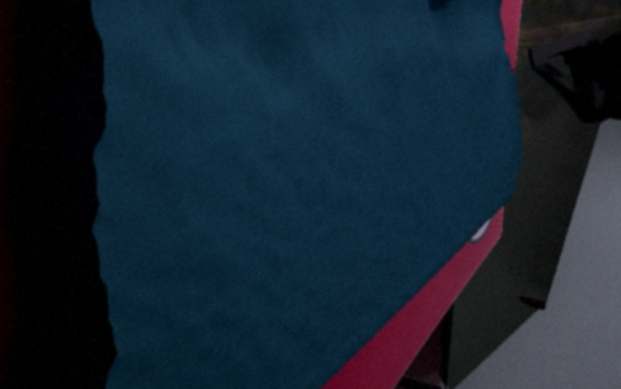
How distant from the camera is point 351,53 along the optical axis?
0.570ft

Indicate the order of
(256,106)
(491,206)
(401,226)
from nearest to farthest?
(256,106) → (401,226) → (491,206)

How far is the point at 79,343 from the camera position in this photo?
112 millimetres

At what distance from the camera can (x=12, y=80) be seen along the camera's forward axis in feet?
0.378

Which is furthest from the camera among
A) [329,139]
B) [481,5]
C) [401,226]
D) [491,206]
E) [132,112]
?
[491,206]

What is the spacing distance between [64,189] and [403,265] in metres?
0.151

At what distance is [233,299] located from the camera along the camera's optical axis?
0.135 metres

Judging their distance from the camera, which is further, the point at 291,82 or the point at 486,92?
the point at 486,92

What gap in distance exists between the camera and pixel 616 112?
471 millimetres

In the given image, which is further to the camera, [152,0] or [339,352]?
[339,352]

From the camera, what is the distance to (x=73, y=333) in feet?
0.369

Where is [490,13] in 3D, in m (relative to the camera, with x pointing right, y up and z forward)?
(0.091, 0.092, 0.332)

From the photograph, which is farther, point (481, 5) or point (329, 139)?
point (481, 5)

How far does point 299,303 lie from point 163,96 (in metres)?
0.076

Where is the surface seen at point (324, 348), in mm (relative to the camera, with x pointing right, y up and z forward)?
(4, -42, 181)

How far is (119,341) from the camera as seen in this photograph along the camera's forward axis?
0.348 ft

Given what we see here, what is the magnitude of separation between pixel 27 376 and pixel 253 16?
8.6 centimetres

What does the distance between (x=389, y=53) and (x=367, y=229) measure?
0.053 metres

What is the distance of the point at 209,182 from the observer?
0.121 m

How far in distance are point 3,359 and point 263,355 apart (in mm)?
56

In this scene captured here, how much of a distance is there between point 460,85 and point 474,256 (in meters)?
0.213

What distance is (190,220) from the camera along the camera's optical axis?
0.118m

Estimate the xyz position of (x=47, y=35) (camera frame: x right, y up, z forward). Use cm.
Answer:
(-4.5, 2.7, 10.6)
